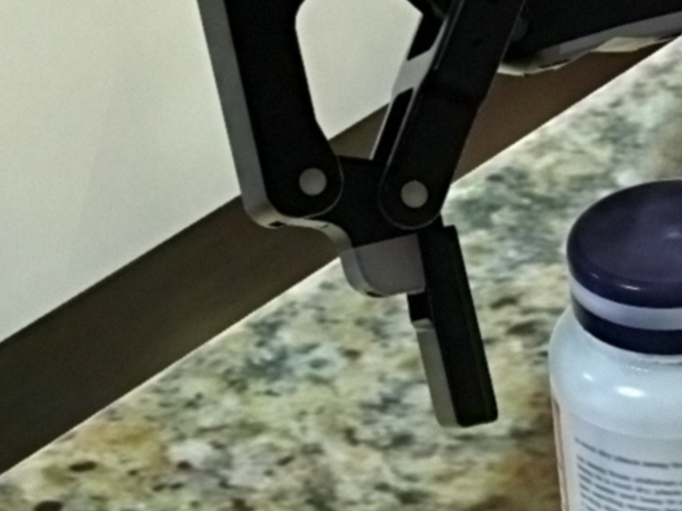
Query: please estimate depth for the point at (x=224, y=61)
Result: 741 mm.
Query: quick check: the point at (x=254, y=407) or the point at (x=584, y=241) closer to cam?
Result: The point at (x=584, y=241).
Query: What's the z-distance of the point at (x=556, y=227) from the camera?
Result: 940 mm.
Query: Compute the depth of the point at (x=317, y=202) in camera coordinates.
Result: 730 mm.
Query: Give me the depth of the point at (x=422, y=200).
Result: 734 mm.
Query: Please tell me the depth of the point at (x=575, y=243) as seen from the camera.
Result: 734 mm.
